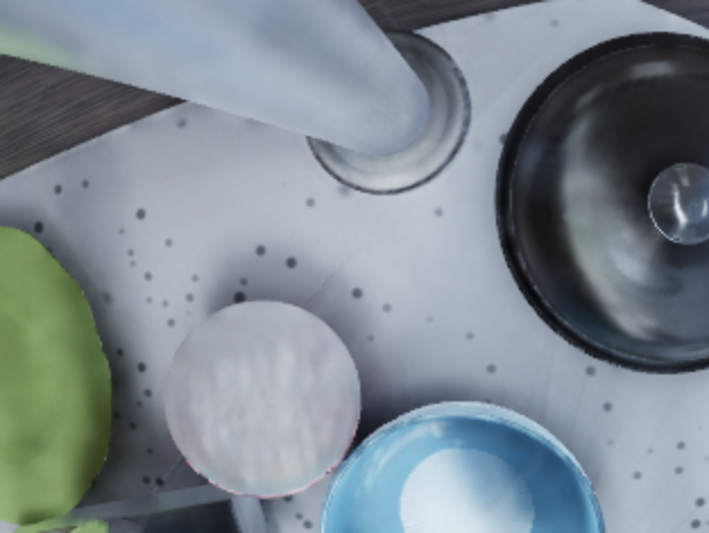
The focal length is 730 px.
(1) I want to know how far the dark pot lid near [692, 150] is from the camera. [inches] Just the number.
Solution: 6.6
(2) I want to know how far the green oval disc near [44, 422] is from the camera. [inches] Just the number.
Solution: 9.0
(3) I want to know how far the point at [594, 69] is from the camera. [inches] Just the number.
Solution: 7.0
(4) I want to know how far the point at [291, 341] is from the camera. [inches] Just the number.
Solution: 7.2
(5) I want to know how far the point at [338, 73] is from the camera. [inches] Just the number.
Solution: 4.0
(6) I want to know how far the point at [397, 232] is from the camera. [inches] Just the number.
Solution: 7.9
